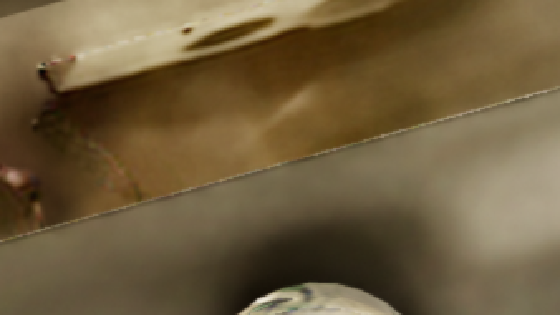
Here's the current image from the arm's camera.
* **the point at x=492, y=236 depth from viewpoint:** 15.2 cm
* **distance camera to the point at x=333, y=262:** 15.5 cm
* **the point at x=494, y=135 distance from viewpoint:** 15.4 cm
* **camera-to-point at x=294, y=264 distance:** 15.6 cm
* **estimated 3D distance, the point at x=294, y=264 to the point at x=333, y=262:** 1.1 cm
